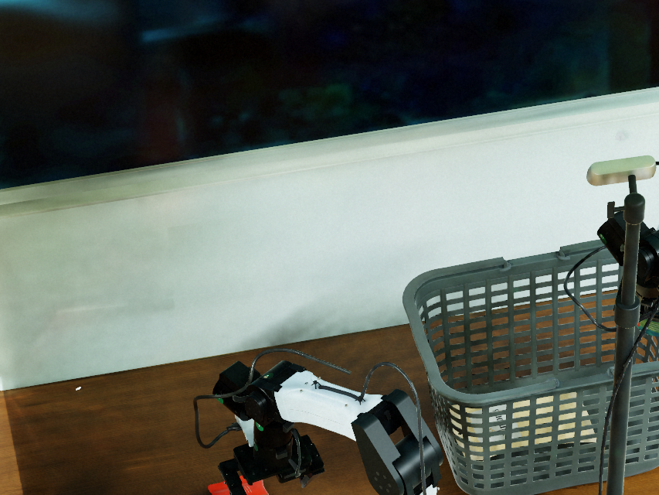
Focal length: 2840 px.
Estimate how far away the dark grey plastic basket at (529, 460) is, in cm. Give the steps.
Actual span ≈ 37.2 cm
Opposite edges: (500, 256), (542, 492)
Span in the image = sqrt((542 - 500)^2 + (492 - 256)^2) = 240 px
Distance = focal length * actual span / span in the image = 2840 * 37.2 / 240 = 440.2 cm
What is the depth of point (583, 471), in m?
4.41
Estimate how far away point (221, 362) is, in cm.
468.8
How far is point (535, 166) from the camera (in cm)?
459.1
